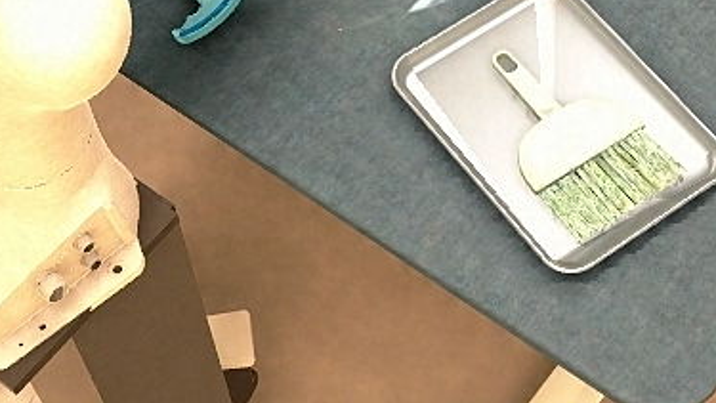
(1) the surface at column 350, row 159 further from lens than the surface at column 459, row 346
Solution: No.
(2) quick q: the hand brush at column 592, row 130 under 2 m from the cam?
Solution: Yes.
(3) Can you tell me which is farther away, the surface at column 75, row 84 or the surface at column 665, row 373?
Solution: The surface at column 665, row 373.
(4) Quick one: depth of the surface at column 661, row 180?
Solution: Approximately 1.36 m.
